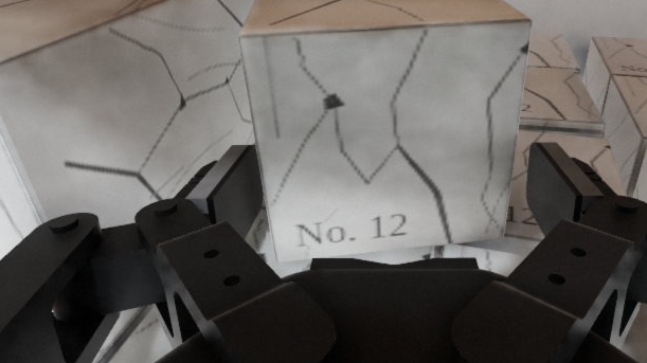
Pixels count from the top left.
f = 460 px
**Question:** Please estimate how far the surface at (186, 111) lies ahead of the gripper tips along its pointing axis.
**Answer:** 15 millimeters

**Question:** Looking at the image, does the surface at (186, 111) sit to the right of the end effector? Write 1 for yes and 0 for no.
**Answer:** 0

**Question:** How far to go forward till I'm level with the surface at (627, 153)?
**Answer:** 77 millimeters

**Question:** Relative to the TCP, is the surface at (627, 153) off to the right? Write 1 for yes and 0 for no.
**Answer:** 1

